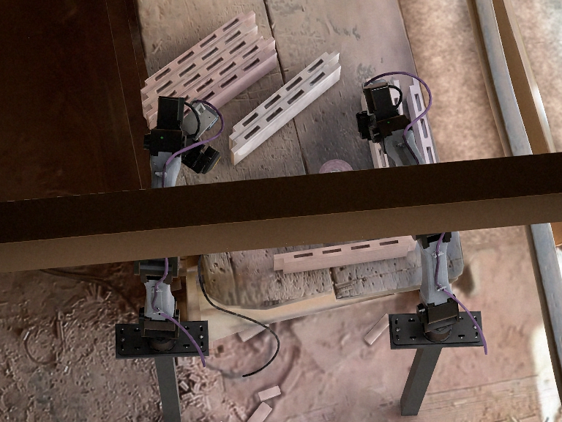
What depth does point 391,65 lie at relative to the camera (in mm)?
4515

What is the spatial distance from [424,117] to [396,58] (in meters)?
0.211

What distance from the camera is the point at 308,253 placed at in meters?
4.264

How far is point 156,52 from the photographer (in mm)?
4515

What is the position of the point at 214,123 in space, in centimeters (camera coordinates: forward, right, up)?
(413.6, -14.6, 19.1)

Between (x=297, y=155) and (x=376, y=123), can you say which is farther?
(x=297, y=155)

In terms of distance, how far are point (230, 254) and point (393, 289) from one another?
0.382 meters

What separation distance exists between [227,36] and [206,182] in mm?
349

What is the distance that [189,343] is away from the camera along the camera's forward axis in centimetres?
425.0

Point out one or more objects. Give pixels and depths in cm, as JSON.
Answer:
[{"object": "pinkish brown slotted tile", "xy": [355, 256], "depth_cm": 429.4}]

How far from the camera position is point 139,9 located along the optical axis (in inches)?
179.23

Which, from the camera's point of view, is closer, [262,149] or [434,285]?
[434,285]

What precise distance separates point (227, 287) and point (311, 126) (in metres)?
0.444

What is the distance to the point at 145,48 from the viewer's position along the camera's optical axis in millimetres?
4518

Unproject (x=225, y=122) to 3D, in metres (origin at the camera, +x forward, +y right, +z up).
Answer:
(4.456, -0.130, 0.208)

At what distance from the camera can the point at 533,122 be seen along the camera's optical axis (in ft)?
16.043

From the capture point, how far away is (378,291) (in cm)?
432.0
